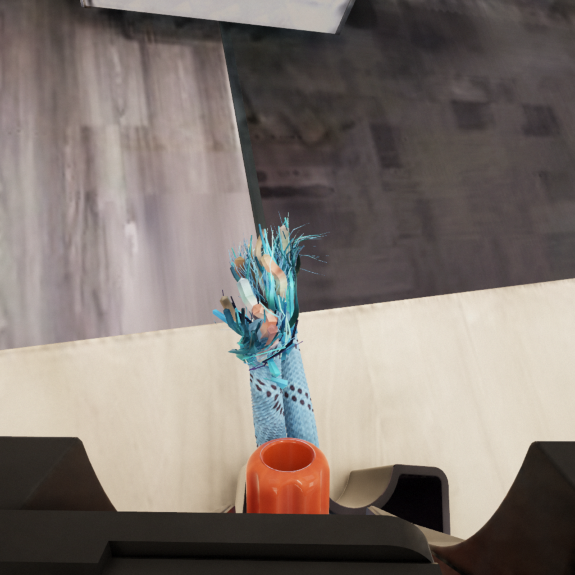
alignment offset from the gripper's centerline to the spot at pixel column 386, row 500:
0.04 meters to the right, 0.02 meters down
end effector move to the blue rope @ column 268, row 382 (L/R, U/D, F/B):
0.01 meters to the left, 0.04 meters up, 0.02 meters forward
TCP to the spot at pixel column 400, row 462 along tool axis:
0.09 meters
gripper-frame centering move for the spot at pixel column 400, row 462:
0.06 meters to the right, 0.06 meters down
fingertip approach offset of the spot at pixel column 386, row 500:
0.03 meters
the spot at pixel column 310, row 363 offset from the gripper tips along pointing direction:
0.11 meters
